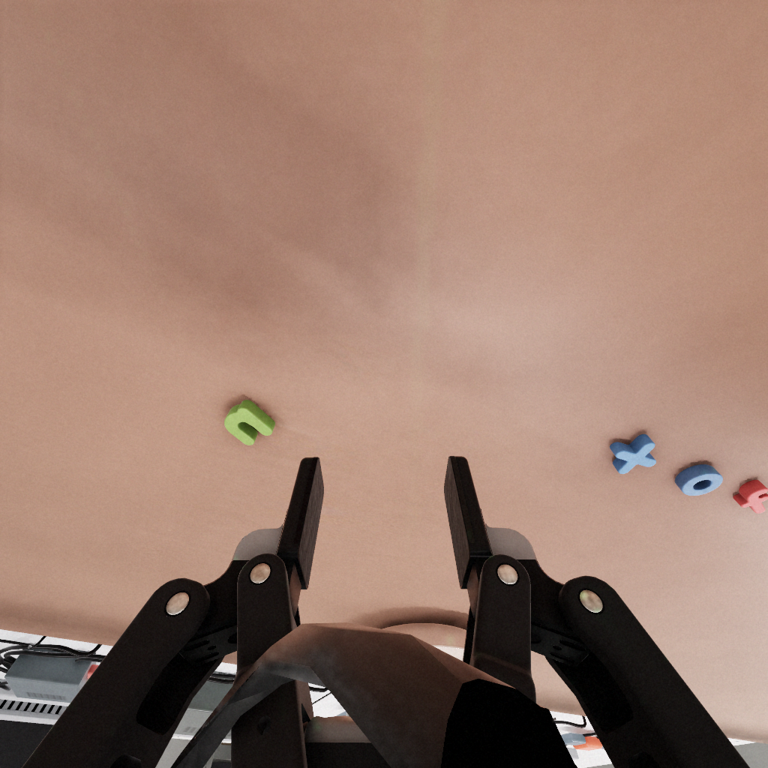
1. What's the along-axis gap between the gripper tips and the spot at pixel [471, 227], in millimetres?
Close to 71 millimetres.
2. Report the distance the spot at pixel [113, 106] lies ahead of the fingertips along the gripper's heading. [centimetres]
Approx. 7.1 centimetres.
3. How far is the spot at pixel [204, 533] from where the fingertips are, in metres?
It measures 0.248 metres.
